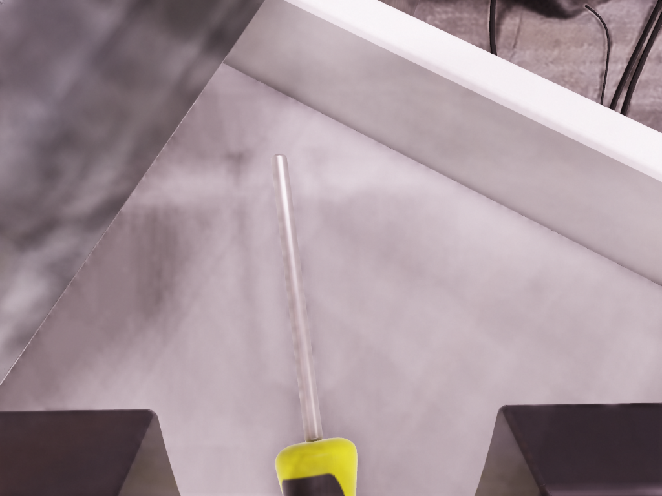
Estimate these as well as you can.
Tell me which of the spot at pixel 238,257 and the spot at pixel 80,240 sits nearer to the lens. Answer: The spot at pixel 80,240.
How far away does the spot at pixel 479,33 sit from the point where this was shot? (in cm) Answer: Around 100.1cm.
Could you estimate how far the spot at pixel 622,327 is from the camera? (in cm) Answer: Around 19.6cm.
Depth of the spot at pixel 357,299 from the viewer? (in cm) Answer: Around 20.1cm.
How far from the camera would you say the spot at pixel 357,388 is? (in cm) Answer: Around 19.3cm.
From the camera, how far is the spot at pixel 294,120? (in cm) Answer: Around 21.9cm.
